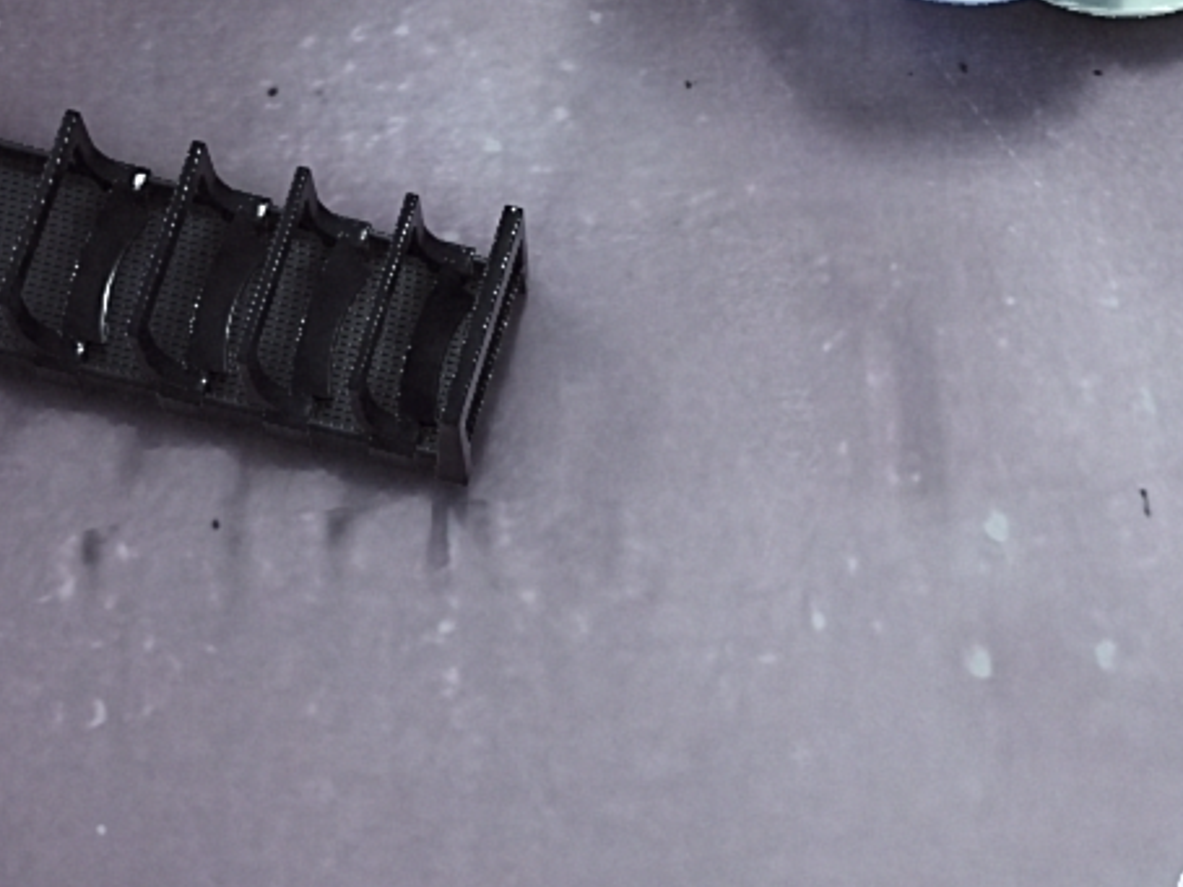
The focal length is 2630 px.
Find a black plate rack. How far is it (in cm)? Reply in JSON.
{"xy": [89, 240], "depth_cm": 129.5}
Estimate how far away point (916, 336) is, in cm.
133.9
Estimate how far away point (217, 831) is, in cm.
122.8
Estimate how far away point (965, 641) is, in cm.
128.9
